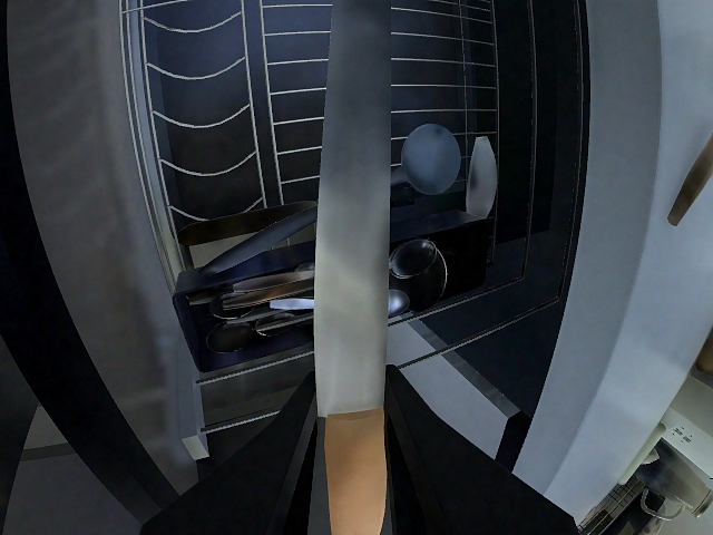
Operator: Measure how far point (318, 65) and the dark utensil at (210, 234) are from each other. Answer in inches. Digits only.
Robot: 8.7
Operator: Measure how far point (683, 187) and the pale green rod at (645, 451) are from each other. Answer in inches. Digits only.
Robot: 25.9
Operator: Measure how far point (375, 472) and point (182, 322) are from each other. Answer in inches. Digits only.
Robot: 9.6
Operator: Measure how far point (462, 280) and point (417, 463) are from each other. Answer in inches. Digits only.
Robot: 15.8
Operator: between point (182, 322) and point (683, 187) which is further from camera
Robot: point (182, 322)
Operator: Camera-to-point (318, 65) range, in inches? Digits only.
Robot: 14.1
